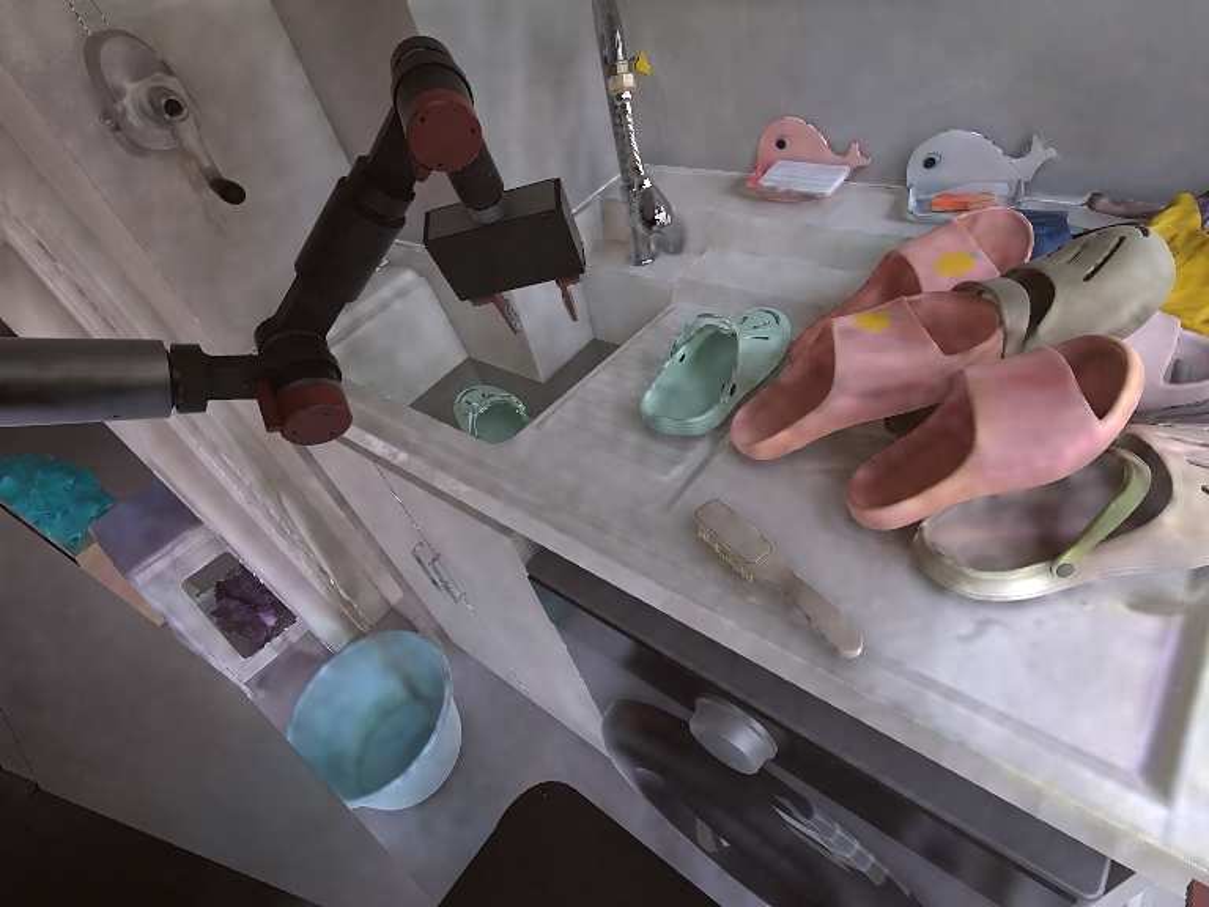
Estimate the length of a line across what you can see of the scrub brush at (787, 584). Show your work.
Physical size ≈ 18.9 cm
Opposite edges: (696, 508), (862, 647)
Size in pixels = √((862 - 696)² + (647 - 508)²) = 217 px
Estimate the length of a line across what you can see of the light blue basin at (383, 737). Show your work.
Physical size ≈ 38.8 cm
Opposite edges: (330, 658), (442, 782)
Size in pixels = √((442 - 330)² + (782 - 658)²) = 167 px
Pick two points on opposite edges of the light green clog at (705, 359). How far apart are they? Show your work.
Physical size ≈ 10.3 cm
Opposite edges: (680, 333), (742, 396)
Size in pixels = √((742 - 680)² + (396 - 333)²) = 88 px
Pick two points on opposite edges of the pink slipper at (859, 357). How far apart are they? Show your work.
Physical size ≈ 9.8 cm
Opposite edges: (846, 316), (880, 418)
Size in pixels = √((880 - 846)² + (418 - 316)²) = 108 px
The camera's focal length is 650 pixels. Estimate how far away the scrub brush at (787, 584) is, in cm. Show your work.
Distance from the camera = focal length × physical size / size in pixels = 650 × 18.9 / 217 = 56.6 cm
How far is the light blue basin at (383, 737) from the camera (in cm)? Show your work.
Distance from the camera = focal length × physical size / size in pixels = 650 × 38.8 / 167 = 151.0 cm
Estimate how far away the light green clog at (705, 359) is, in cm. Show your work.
Distance from the camera = focal length × physical size / size in pixels = 650 × 10.3 / 88 = 76.1 cm
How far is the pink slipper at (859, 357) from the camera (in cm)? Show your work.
Distance from the camera = focal length × physical size / size in pixels = 650 × 9.8 / 108 = 59.0 cm
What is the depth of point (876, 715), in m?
0.494
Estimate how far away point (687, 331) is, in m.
0.765
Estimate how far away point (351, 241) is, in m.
0.537
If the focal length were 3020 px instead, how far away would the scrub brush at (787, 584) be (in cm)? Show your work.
Distance from the camera = focal length × physical size / size in pixels = 3020 × 18.9 / 217 = 263.0 cm
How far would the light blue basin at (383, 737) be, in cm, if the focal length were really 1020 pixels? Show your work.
Distance from the camera = focal length × physical size / size in pixels = 1020 × 38.8 / 167 = 237.0 cm
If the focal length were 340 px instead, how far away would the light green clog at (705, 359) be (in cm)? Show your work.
Distance from the camera = focal length × physical size / size in pixels = 340 × 10.3 / 88 = 39.8 cm
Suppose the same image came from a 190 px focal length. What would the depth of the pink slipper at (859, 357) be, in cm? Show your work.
Distance from the camera = focal length × physical size / size in pixels = 190 × 9.8 / 108 = 17.2 cm
